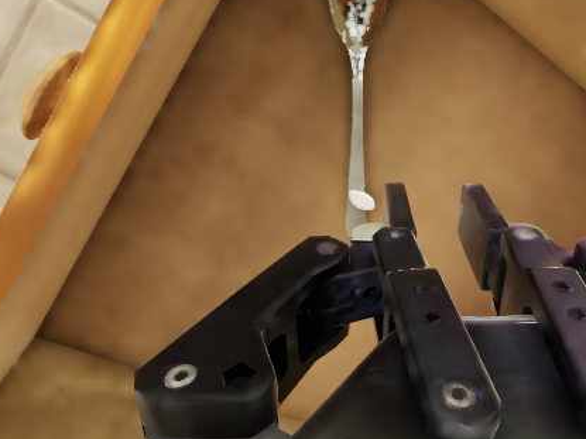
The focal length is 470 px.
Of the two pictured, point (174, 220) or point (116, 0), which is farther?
point (174, 220)

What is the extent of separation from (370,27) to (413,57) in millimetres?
33

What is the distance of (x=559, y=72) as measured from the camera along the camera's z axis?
281 mm

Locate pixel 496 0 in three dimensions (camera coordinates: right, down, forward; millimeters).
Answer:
(118, -127, 246)

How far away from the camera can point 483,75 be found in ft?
0.92

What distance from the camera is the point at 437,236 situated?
0.32 meters

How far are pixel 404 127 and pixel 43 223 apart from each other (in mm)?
205

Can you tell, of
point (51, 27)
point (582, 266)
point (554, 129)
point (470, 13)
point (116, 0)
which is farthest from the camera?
point (51, 27)

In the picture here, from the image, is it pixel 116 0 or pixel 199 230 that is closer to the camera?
pixel 116 0

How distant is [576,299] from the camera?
8.5 centimetres

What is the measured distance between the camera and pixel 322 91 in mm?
279

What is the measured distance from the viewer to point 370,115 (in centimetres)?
28.6

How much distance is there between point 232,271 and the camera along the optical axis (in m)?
0.32

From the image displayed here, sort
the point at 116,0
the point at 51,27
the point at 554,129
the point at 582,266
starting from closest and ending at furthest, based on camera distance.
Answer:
the point at 582,266 < the point at 116,0 < the point at 554,129 < the point at 51,27

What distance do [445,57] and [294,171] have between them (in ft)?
0.39

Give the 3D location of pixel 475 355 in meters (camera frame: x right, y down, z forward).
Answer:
(0.031, 0.023, 0.076)

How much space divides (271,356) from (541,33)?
24.6 cm

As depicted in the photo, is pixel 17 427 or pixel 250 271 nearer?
pixel 17 427

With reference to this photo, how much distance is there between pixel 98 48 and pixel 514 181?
27.0 cm

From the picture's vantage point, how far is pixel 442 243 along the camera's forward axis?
32.2 centimetres

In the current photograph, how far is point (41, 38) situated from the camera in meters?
0.84

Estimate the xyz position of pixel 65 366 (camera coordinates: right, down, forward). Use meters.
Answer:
(-0.131, 0.087, 0.318)

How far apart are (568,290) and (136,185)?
255 mm
